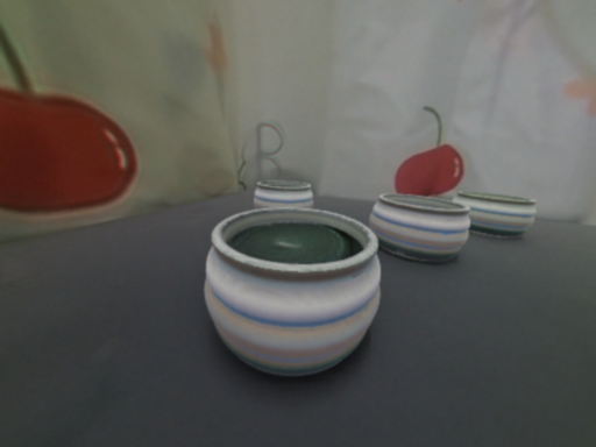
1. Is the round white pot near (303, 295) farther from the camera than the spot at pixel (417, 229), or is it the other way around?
the spot at pixel (417, 229)
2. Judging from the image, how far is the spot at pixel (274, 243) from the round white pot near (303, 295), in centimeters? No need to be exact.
about 3 cm
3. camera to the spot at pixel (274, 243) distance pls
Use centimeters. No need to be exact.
about 7 cm
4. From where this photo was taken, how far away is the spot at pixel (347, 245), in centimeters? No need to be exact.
about 7 cm
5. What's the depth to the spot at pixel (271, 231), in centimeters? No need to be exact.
about 8 cm
